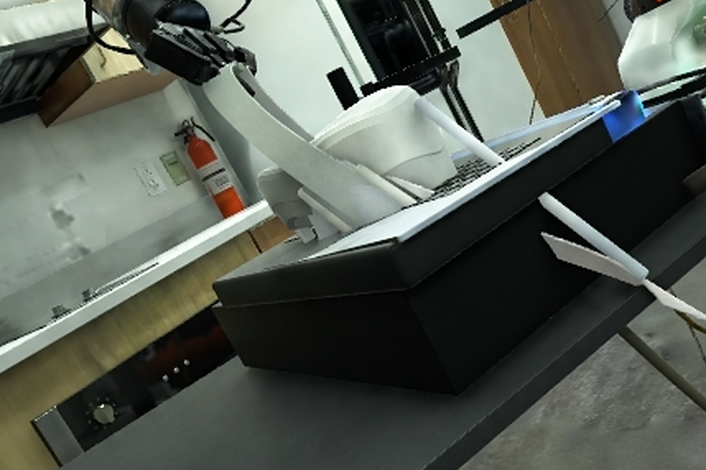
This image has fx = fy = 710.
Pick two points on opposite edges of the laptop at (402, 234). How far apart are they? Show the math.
Actual size ≈ 37.1 cm
Edges: (268, 303), (643, 112)
Apparent size = √((643 - 268)² + (303 - 112)²) = 421 px
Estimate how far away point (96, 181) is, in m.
2.199
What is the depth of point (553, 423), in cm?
193.5
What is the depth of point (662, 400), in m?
1.784
